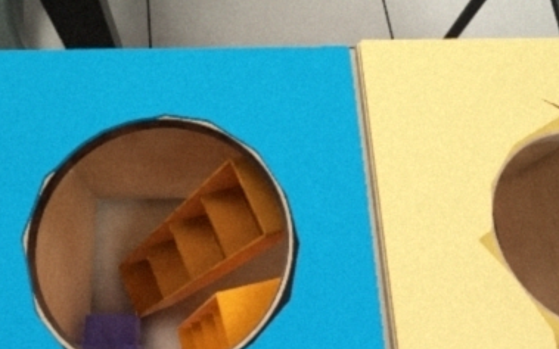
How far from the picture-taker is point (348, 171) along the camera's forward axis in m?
0.15

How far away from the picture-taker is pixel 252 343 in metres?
0.13

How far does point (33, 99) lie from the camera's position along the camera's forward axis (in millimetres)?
145

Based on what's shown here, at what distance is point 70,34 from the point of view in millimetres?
705

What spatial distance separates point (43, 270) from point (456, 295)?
0.16 meters

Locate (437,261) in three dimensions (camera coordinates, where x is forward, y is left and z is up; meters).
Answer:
(0.142, -0.044, -0.025)

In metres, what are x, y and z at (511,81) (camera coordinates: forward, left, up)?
(0.166, -0.074, 0.030)

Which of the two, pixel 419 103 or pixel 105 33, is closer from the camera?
pixel 419 103

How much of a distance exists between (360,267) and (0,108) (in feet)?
0.40

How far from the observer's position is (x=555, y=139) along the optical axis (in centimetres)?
16.8

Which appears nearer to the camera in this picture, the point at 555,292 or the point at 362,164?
the point at 362,164

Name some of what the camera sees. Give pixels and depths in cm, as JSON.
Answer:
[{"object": "wooden box", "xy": [503, 206], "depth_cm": 29.8}, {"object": "orange toy block", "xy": [224, 202], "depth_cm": 19.4}]

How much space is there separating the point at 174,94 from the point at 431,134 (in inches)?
3.23

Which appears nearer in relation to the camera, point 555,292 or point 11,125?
point 11,125

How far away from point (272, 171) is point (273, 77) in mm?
33

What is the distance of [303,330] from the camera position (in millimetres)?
129

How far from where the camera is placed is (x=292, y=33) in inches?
48.73

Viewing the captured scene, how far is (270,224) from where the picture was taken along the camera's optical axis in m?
0.16
